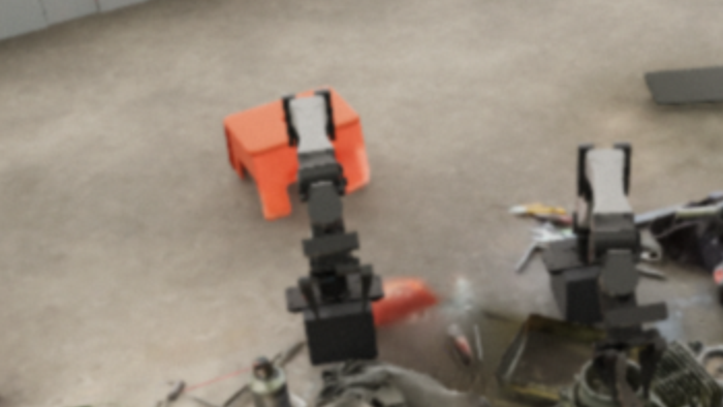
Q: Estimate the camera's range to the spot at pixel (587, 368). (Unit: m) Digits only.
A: 1.90
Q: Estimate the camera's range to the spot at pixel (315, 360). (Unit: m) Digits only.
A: 2.37
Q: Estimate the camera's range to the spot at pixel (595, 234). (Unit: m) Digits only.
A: 1.80
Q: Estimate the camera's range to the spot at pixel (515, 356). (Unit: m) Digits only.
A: 2.32
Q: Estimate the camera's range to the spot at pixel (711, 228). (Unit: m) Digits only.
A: 2.49
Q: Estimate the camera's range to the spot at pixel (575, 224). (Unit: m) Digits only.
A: 2.30
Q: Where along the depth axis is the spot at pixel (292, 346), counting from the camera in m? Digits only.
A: 2.43
